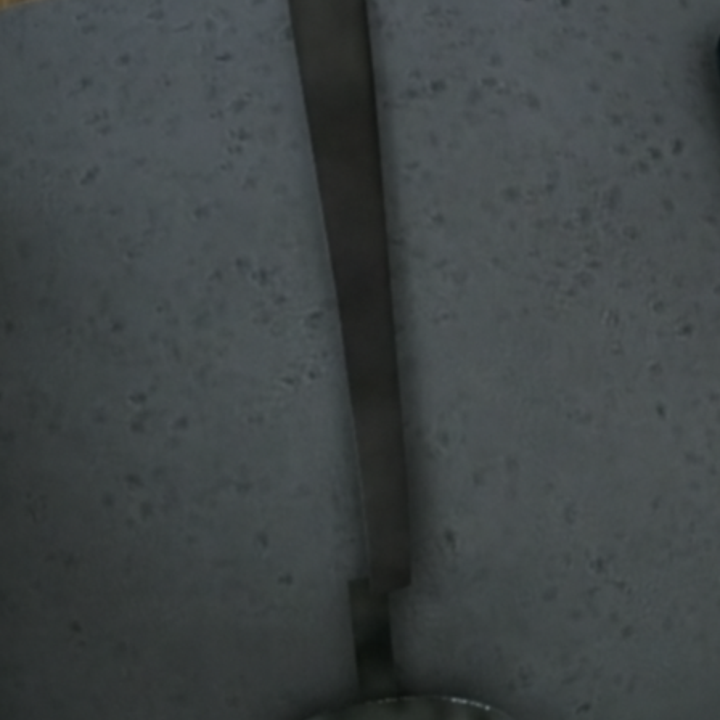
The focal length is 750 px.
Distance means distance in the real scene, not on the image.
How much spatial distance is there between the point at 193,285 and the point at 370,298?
44 mm

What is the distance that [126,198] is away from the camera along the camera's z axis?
0.183 meters

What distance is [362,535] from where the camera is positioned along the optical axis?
18.6 cm

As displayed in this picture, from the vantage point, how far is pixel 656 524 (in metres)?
0.193

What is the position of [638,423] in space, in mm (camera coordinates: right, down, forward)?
(76, 16, 193)

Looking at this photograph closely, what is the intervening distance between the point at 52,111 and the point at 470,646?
0.183 meters

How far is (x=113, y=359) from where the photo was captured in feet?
0.596

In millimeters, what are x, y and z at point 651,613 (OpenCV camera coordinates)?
(84, 70, 192)

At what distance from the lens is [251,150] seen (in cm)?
18.6

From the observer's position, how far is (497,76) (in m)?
0.193

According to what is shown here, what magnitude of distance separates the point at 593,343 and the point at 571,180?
0.044 metres

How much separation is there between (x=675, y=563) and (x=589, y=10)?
0.160m

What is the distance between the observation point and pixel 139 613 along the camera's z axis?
18.0 cm

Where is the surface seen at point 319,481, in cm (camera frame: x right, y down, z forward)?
(-1.0, 3.0, 18.5)

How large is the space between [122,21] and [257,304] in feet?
0.292

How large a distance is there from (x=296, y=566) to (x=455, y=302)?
0.079 meters

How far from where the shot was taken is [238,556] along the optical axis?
18.3cm

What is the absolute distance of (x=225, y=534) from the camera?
0.600 ft
